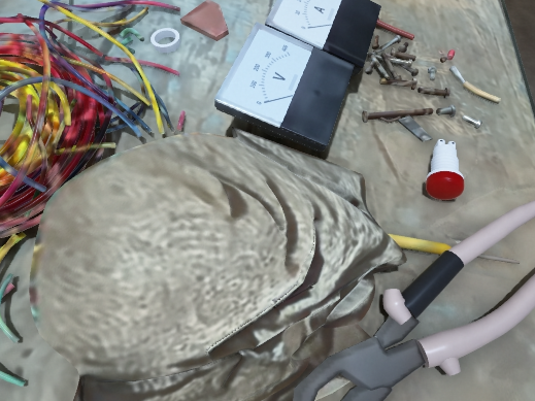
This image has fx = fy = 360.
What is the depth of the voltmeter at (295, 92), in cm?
27.6
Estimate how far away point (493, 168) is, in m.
0.30
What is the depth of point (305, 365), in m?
0.22
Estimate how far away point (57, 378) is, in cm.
22.0
